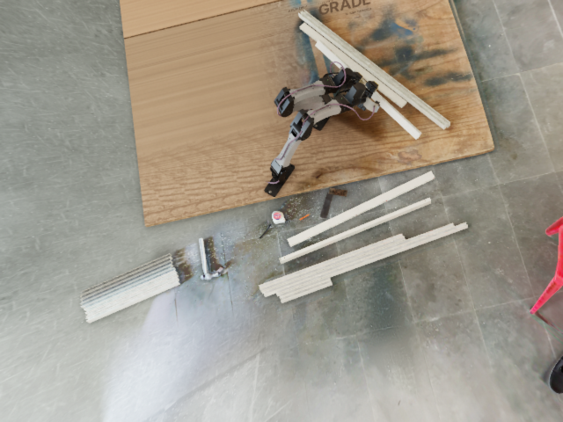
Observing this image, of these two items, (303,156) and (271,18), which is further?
(271,18)

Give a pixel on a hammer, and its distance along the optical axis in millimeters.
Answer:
(204, 265), 3808 millimeters

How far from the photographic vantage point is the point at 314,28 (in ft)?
13.875

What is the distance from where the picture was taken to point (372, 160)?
3.876m

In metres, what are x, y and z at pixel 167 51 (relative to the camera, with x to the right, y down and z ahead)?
(-0.656, -0.919, 4.341)

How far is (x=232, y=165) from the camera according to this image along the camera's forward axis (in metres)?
3.994

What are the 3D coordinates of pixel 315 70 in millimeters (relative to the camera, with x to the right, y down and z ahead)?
(186, -769, 4133)

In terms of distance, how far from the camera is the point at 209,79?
422.2 cm

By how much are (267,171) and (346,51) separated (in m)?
0.808

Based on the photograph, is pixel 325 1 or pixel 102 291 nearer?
pixel 102 291

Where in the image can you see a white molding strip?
(415,131)

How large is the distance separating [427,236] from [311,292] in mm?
622

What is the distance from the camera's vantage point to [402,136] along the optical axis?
3.900m

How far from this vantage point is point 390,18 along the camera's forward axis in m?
4.184

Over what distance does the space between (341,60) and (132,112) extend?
3.942ft

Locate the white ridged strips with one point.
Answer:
(132, 295)

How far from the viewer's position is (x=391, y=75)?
404.7cm

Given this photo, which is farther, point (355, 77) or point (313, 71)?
point (313, 71)

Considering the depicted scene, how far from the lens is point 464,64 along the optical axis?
4000 millimetres

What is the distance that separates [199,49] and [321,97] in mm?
869
